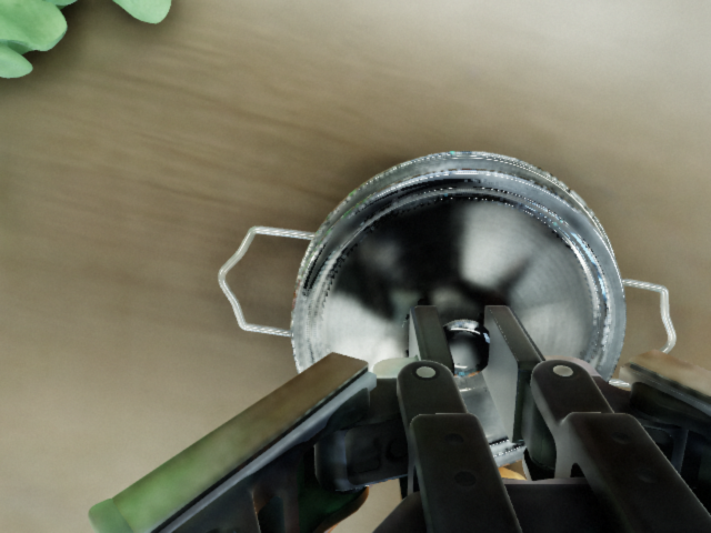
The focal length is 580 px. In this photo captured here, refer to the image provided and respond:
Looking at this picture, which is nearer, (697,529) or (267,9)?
(697,529)

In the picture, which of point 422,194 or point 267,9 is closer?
point 422,194

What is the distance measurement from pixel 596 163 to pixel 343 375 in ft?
0.423

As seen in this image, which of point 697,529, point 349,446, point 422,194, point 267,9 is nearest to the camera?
point 697,529

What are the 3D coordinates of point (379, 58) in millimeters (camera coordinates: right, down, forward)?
(8, -66, 185)

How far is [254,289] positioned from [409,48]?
0.315 feet

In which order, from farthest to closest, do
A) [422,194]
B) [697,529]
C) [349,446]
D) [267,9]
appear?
1. [267,9]
2. [422,194]
3. [349,446]
4. [697,529]

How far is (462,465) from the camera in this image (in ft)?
0.287

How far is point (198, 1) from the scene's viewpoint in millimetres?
179

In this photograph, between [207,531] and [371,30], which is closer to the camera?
[207,531]

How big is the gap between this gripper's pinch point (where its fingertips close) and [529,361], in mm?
38

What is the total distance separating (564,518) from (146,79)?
169mm

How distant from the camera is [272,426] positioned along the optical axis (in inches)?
3.88

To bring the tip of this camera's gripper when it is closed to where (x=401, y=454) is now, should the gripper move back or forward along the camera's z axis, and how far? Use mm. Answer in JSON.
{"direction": "back", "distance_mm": 48}

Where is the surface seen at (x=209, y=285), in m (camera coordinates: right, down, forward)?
(-0.052, 0.007, 0.206)

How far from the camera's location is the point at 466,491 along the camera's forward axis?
0.271ft

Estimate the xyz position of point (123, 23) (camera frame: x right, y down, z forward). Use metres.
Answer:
(-0.072, -0.075, 0.180)

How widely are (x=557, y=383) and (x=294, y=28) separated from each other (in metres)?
0.131

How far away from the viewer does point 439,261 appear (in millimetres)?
163

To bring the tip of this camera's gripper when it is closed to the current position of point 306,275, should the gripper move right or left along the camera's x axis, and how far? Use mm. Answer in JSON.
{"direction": "left", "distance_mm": 44}

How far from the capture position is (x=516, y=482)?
9.6 centimetres

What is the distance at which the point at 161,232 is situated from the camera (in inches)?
7.89

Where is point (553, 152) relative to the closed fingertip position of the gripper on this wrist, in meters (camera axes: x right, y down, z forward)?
(0.036, -0.058, 0.025)

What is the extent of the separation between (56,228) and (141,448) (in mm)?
90

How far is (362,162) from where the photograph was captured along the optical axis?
0.194 metres

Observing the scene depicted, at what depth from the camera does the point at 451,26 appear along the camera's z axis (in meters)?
0.182
